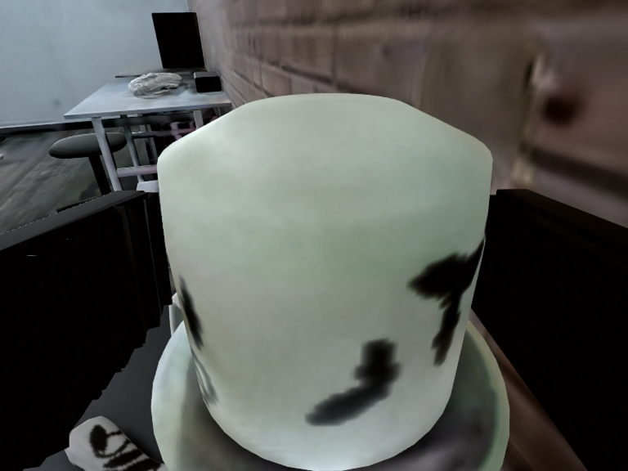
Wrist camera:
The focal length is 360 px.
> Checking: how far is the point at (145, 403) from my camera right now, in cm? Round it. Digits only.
27
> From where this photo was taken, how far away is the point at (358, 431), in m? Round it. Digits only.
0.06
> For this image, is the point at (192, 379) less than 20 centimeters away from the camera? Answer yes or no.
yes
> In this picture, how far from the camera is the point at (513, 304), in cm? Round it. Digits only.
6
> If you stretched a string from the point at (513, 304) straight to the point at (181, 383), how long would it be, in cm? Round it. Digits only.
7
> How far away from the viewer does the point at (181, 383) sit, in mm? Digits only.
86
